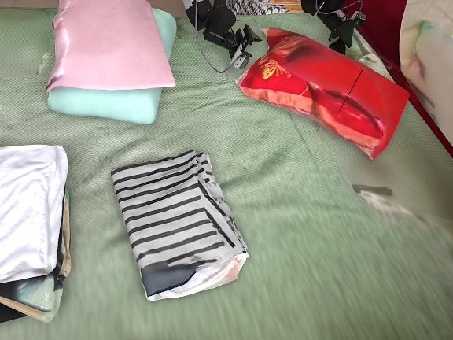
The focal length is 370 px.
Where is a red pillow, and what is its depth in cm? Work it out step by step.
Location: (299, 78)
Opposite edges: (261, 57), (396, 126)
Span in the image = sqrt((396 - 261)**2 + (126 - 57)**2) = 152 px
Real span ~ 52.7 cm
Distance = focal length * real span / span in the image = 370 * 52.7 / 152 = 128.3 cm
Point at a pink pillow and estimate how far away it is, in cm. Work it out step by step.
Location: (85, 46)
Opposite edges: (55, 46), (162, 43)
Span in the image = sqrt((162 - 55)**2 + (46 - 43)**2) = 107 px
Real span ~ 30.0 cm
Distance = focal length * real span / span in the image = 370 * 30.0 / 107 = 103.7 cm
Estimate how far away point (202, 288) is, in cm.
83.2
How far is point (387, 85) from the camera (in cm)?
134.7
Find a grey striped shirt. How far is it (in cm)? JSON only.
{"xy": [171, 251], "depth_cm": 84.0}
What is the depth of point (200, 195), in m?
0.932
